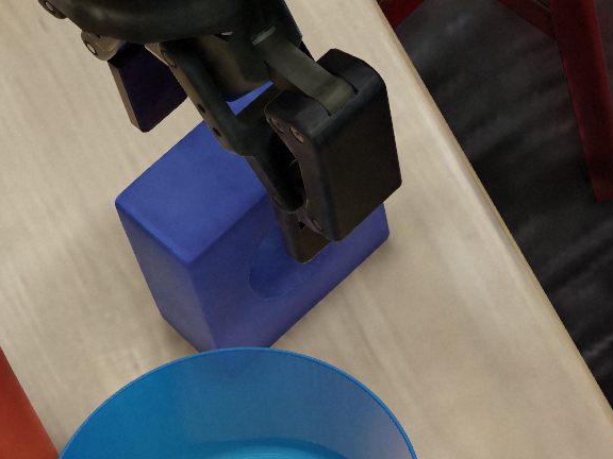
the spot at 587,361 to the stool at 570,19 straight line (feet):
0.9
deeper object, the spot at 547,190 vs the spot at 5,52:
spot at 547,190
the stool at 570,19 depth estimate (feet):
5.8
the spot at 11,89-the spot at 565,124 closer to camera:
spot at 11,89
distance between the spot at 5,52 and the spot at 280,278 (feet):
0.5
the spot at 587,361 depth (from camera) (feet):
6.2
